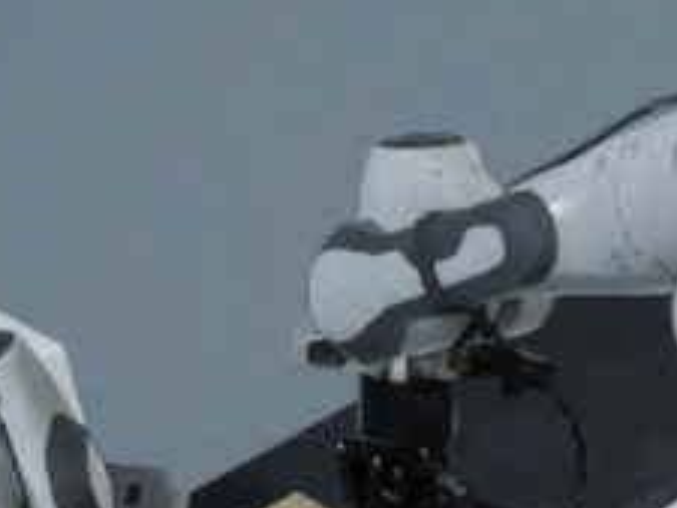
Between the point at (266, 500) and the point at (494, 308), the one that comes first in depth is the point at (494, 308).
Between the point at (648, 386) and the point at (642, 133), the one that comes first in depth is the point at (642, 133).
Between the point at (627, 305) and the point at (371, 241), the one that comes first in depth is the point at (371, 241).
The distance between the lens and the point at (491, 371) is 6.4 feet.
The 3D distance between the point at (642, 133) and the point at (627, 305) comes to 4.4 feet.
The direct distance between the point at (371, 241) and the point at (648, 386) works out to 3.5 feet.
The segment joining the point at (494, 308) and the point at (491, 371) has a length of 0.6 feet.
